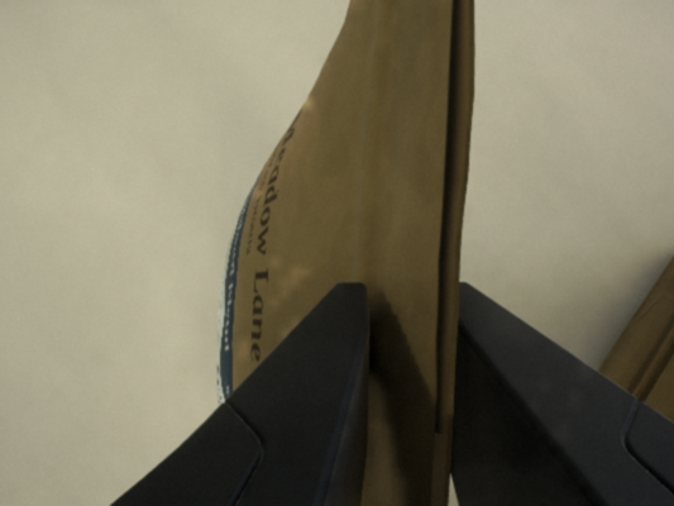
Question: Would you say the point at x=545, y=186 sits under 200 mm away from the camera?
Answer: no

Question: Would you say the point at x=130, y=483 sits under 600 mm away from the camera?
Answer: yes

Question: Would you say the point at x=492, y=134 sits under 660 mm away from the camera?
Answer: yes

